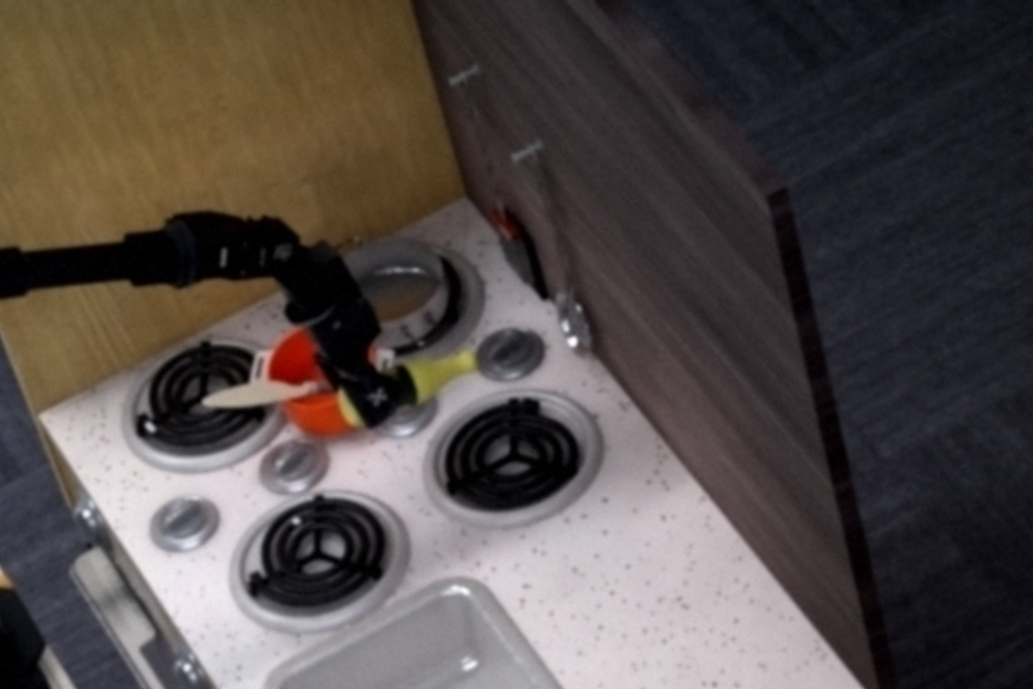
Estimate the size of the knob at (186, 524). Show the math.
True size ≈ 5.5 cm
Edge pixels: (148, 524), (219, 524)
Size in the image = 219 - 148 = 71 px
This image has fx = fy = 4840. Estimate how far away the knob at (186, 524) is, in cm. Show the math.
Depth = focal length * true size / size in the image = 4840 * 5.5 / 71 = 374.9 cm
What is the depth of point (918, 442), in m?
4.415
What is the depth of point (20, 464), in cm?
462.4
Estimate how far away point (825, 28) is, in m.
4.821
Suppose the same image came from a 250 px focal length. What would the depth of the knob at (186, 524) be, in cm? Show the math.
Depth = focal length * true size / size in the image = 250 * 5.5 / 71 = 19.4 cm
